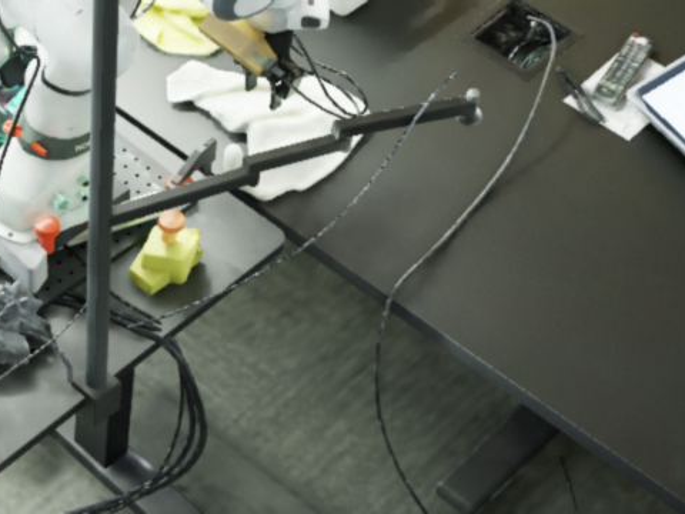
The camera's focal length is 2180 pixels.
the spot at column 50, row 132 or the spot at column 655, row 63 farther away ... The spot at column 655, row 63.
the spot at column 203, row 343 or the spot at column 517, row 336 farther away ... The spot at column 203, row 343.
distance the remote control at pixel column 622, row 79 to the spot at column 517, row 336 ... 0.6 metres.
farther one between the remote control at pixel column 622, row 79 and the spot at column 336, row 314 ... The spot at column 336, row 314.
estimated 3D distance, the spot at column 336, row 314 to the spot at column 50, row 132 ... 1.2 metres.
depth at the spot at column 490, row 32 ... 3.7 metres.
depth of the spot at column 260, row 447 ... 4.0 metres.
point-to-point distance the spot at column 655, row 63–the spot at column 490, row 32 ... 0.3 metres.
